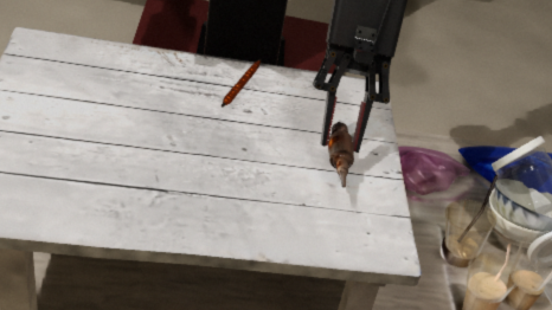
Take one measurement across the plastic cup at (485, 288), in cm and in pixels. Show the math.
Physical size ~ 7.1 cm
Opposite edges: (466, 286), (509, 292)
Apparent size = sqrt((509 - 466)**2 + (292 - 286)**2) = 43 px
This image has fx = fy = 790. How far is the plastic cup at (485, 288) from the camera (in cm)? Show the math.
Depth = focal length * physical size / apparent size = 790 * 7.1 / 43 = 130.4 cm
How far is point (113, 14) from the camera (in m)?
1.871
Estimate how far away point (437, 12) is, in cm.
229.7
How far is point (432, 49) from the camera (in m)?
2.121
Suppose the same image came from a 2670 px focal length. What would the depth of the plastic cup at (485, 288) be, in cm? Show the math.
Depth = focal length * physical size / apparent size = 2670 * 7.1 / 43 = 440.9 cm
